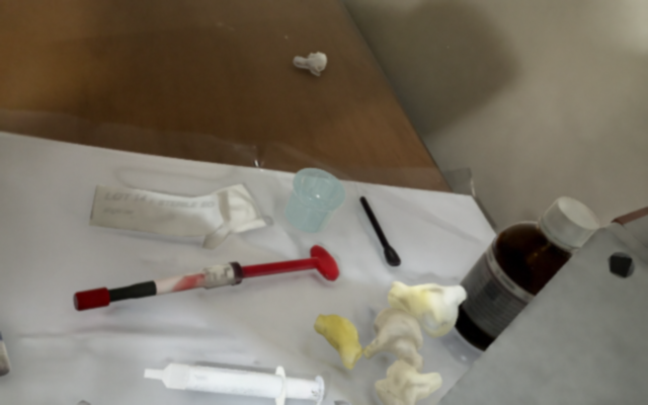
Input: What's the range from the camera to pixel [163, 227] in centimetres? Use a full sentence.
Output: The estimated depth of pixel [163, 227] from the camera is 35.5 centimetres.
Input: Estimate the camera's range to the white plastic tube near [254, 381]. In centimetres, please. Use a full sentence.
Output: The photo places the white plastic tube near [254, 381] at a depth of 29.4 centimetres.
Input: From where this photo was taken, how far away is the small translucent container near [307, 193] in centimetres? Use a full sentence.
Output: Measured from the camera, the small translucent container near [307, 193] is 38.7 centimetres away.
Input: Camera-wise, pixel [219, 102] or the white paper strip near [191, 223], which is closer? Use a full sentence.
Output: Of pixel [219, 102] and the white paper strip near [191, 223], the shallower in depth is the white paper strip near [191, 223].
Input: Where along the depth axis is pixel [349, 96], counting from the camera in centimetres? Use a full sentence.
Output: The photo places pixel [349, 96] at a depth of 57.1 centimetres.
Input: What's the z-distance of pixel [475, 330] from the camera in centimetres? Use a full sentence.
Output: The range from the camera to pixel [475, 330] is 37.4 centimetres.
Input: From the white plastic tube near [254, 381], how far is the white paper strip near [191, 223] in centimetres? Use a full sentence.
Output: The direct distance between the white plastic tube near [254, 381] and the white paper strip near [191, 223] works out to 11.1 centimetres.
